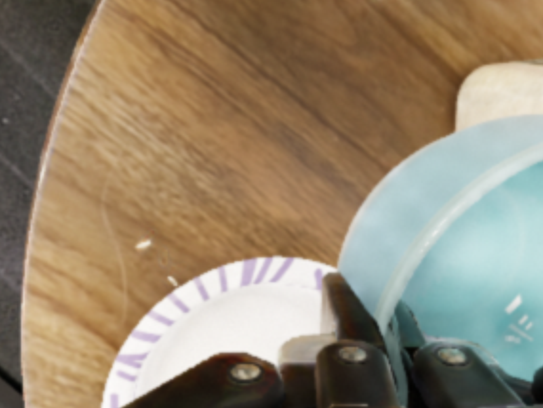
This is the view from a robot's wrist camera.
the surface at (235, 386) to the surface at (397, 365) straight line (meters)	0.034
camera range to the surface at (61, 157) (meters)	0.327
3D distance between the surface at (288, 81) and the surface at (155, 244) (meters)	0.098
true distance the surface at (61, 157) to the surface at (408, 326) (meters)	0.224
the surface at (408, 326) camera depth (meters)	0.142
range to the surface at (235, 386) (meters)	0.114
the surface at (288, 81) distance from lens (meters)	0.351
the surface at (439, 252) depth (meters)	0.205
